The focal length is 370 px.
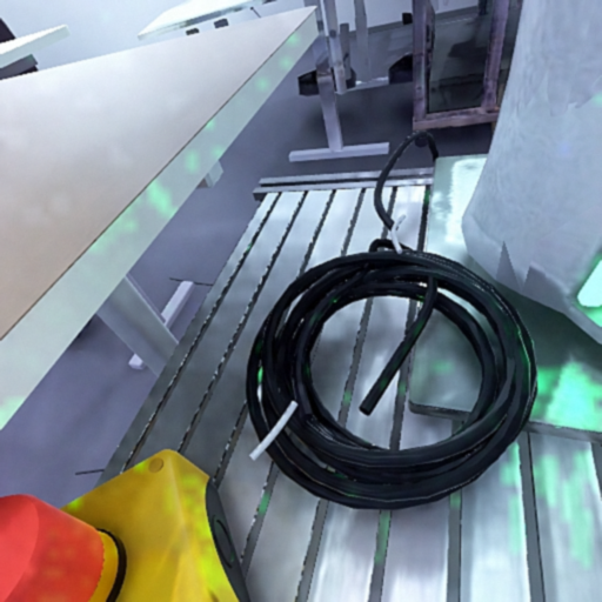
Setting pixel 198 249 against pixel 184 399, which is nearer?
pixel 184 399

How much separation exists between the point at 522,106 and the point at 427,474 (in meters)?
0.168

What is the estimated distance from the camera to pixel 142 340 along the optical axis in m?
0.500

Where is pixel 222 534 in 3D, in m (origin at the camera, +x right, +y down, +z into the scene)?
(-0.036, 0.107, 0.169)

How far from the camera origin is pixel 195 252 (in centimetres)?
171.3

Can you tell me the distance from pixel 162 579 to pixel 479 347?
168 mm

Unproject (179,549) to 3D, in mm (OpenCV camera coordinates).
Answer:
(-44, 90, 133)

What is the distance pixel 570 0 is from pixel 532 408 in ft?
0.528

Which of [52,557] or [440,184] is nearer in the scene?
[52,557]

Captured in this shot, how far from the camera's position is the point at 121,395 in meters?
1.241

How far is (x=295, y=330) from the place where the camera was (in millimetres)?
221

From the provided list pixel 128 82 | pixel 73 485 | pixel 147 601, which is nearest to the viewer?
pixel 147 601

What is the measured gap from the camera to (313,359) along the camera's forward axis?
9.44 inches

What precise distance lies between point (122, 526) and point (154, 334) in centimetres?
38.6

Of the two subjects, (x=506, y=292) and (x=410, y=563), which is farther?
(x=506, y=292)

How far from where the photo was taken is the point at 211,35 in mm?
332

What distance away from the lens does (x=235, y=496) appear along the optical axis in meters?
0.193

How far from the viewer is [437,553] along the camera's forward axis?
15.8 cm

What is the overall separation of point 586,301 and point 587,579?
11.4cm

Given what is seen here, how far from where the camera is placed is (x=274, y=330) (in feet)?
0.673

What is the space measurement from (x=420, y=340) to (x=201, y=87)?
201 millimetres

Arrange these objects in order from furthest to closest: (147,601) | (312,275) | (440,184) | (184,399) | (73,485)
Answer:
(73,485) > (440,184) > (184,399) > (312,275) > (147,601)

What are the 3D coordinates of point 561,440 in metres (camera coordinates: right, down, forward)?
(0.124, 0.067, 0.176)
